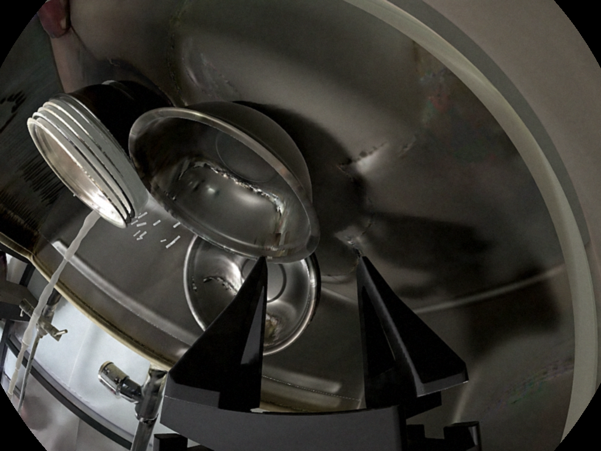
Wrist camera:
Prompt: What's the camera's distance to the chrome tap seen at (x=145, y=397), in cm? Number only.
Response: 21.9

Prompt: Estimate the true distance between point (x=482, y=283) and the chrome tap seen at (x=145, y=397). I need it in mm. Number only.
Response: 475

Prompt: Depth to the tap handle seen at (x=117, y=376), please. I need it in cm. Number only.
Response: 21.8

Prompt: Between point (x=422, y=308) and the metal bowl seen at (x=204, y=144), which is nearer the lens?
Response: metal bowl seen at (x=204, y=144)

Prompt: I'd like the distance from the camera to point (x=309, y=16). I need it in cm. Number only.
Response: 8.2

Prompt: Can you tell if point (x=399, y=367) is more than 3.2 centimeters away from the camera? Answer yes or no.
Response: yes

